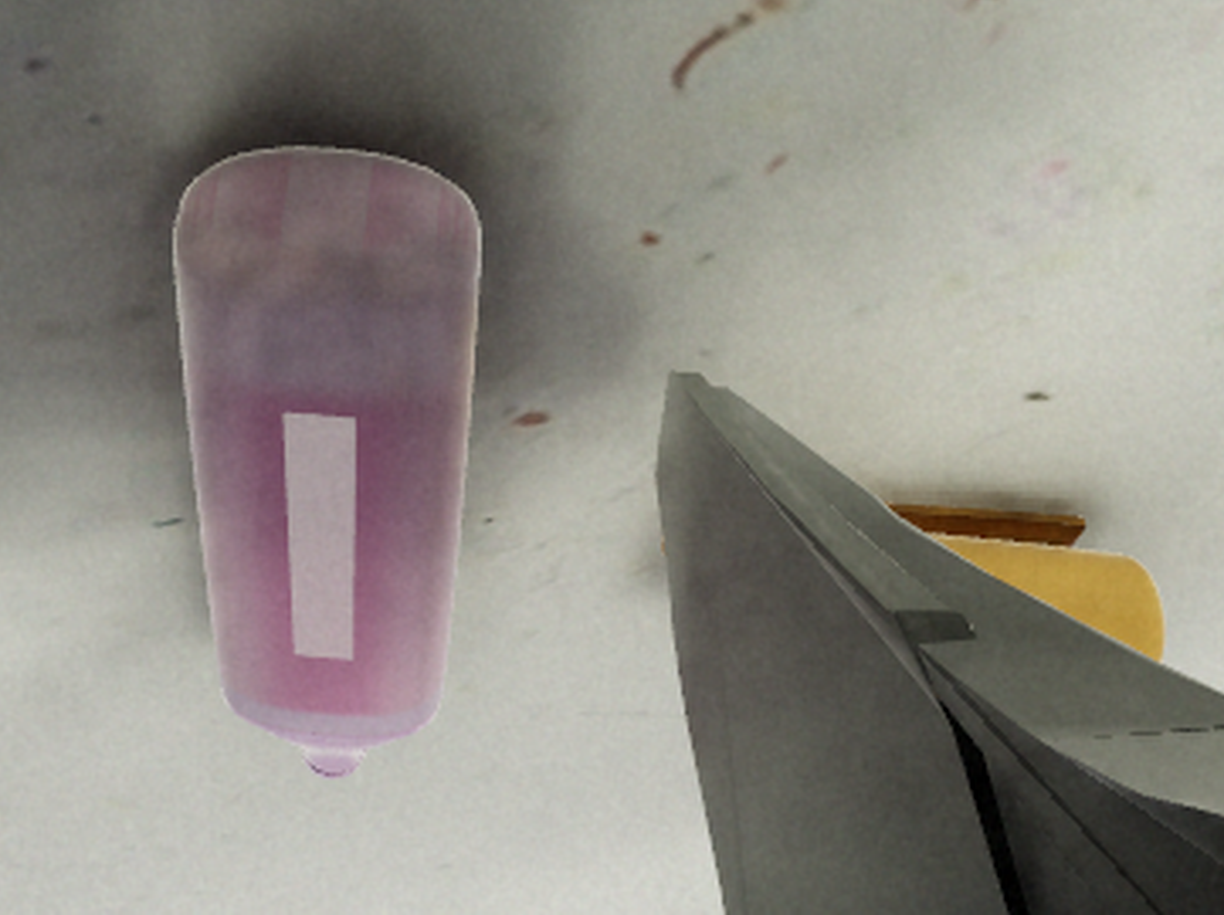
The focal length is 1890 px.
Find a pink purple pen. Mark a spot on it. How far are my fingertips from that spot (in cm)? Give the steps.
Where the fingertips would meet: at (282, 352), depth: about 14.4 cm
Pink purple pen: at (313, 554), depth: about 16.3 cm
Ahead = object depth - fingertip depth = 16.3 - 14.4 = 1.9 cm
Right of the fingertips: about 0.2 cm
Down from the fingertips: about 1.8 cm
Straight-line distance = sqrt(ahead^2 + right^2 + down^2) = sqrt(1.9^2 + 0.2^2 + 1.8^2) = 2.6 cm
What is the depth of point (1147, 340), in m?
0.164
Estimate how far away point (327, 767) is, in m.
0.210
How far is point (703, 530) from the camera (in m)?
0.136
